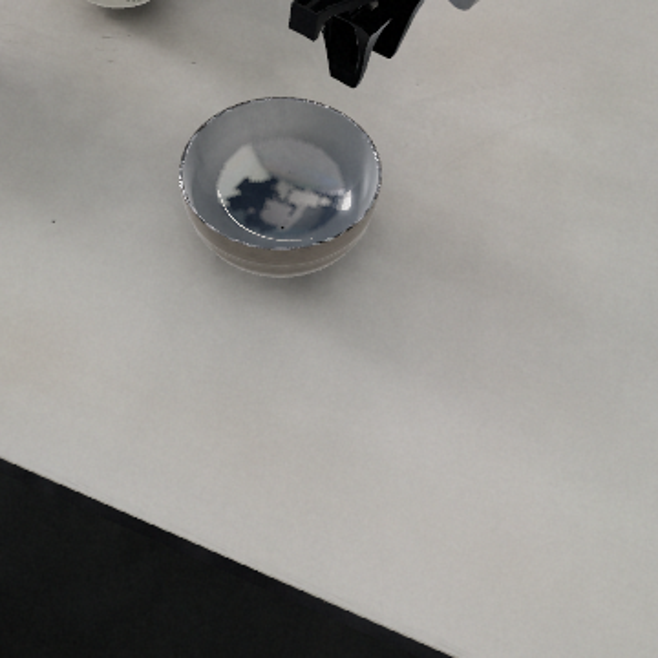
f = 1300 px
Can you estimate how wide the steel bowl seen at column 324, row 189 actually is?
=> Just about 14.0 cm.
